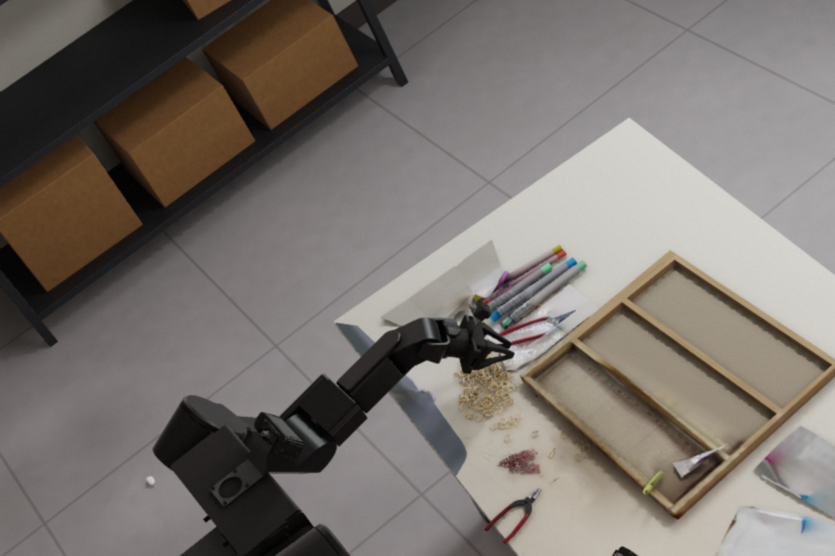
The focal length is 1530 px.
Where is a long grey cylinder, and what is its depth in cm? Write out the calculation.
Location: (558, 281)
Edges: (501, 326), (585, 262)
Span in the image = sqrt((585 - 501)**2 + (326 - 262)**2) = 106 px
Real span ~ 22.0 cm
Depth = focal length * real span / span in the image = 1530 * 22.0 / 106 = 317.5 cm
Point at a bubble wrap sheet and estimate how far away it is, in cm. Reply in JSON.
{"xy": [522, 354], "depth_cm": 301.4}
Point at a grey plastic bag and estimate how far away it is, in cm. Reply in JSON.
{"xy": [829, 481], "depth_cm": 258.0}
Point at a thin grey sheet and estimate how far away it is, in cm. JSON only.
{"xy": [454, 295], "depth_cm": 320.1}
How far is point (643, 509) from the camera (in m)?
2.682
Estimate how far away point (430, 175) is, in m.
4.659
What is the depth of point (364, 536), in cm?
379.3
